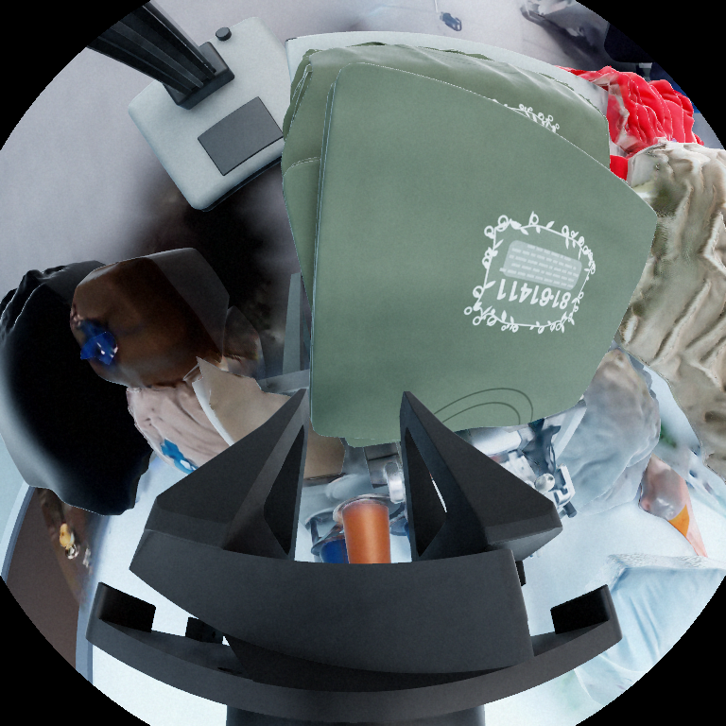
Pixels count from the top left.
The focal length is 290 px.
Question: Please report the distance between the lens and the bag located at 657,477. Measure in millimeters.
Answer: 550 mm

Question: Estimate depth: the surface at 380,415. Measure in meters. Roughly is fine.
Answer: 0.21 m

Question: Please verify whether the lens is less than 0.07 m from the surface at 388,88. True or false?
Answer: false

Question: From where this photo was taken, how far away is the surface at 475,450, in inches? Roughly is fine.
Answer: 3 in

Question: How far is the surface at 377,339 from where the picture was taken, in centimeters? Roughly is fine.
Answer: 17 cm

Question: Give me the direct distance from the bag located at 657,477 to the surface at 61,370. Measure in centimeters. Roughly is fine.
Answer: 178 cm

